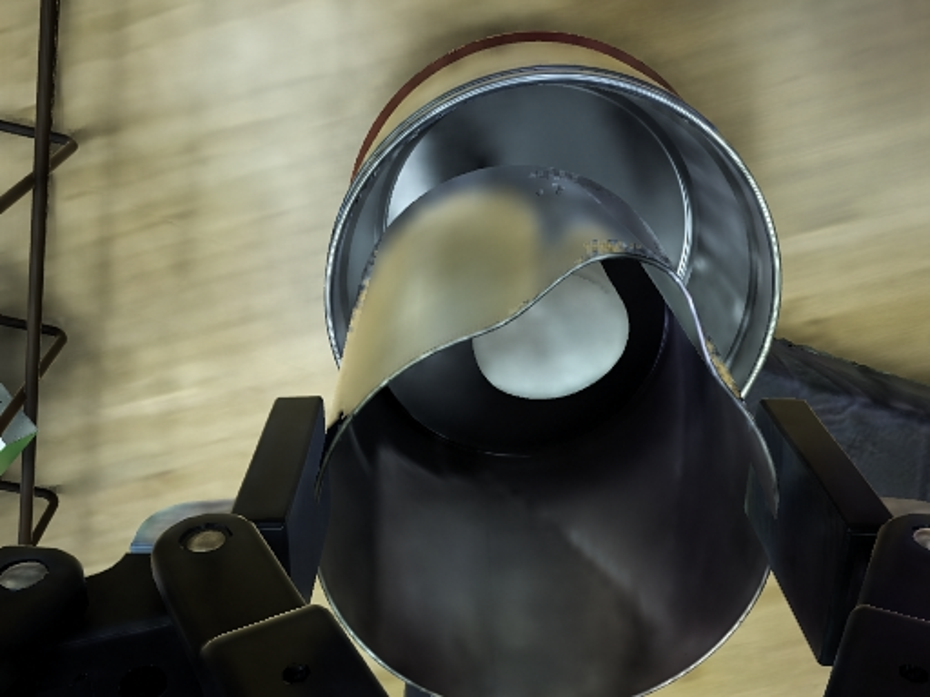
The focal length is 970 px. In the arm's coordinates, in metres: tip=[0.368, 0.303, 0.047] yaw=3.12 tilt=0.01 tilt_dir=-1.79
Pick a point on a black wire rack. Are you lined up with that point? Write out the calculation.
Black wire rack: at (40, 129)
Going straight down, the gripper lands at: (526, 365)
Gap right in the image ≈ -0.125 m
Gap up in the image ≈ 0.027 m
Image right, in the arm's axes = (cos(yaw), sin(yaw)) = (cos(3.12), sin(3.12)) = (-1.000, 0.022)
Image up, in the arm's axes = (-sin(yaw), cos(yaw)) = (-0.022, -1.000)
Move = gap right * image right + gap up * image up = -0.125 * (-1.000, 0.022) + 0.027 * (-0.022, -1.000) = (0.124, -0.030) m
Goal = tip + move = (0.368, 0.303) + (0.124, -0.030) = (0.492, 0.273) m
Length of the move = sqrt(0.124^2 + (-0.030)^2) = 0.128 m
Lined up (within 0.02 m)? 0.128 >= 0.02, so no
